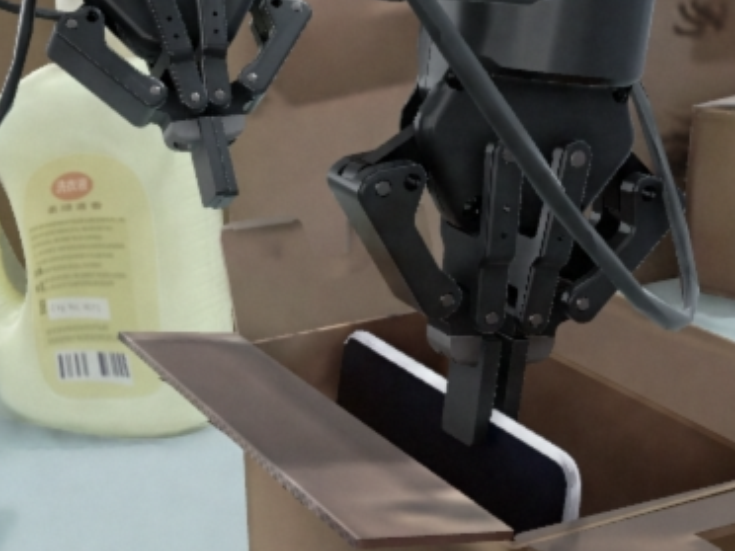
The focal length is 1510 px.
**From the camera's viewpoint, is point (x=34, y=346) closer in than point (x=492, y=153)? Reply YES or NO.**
NO

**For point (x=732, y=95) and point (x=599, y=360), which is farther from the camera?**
Point (x=732, y=95)

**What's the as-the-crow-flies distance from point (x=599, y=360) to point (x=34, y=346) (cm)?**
42.1 cm

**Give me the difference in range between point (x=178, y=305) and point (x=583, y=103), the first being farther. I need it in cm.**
35.3 cm

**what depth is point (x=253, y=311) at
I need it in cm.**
62.5 cm

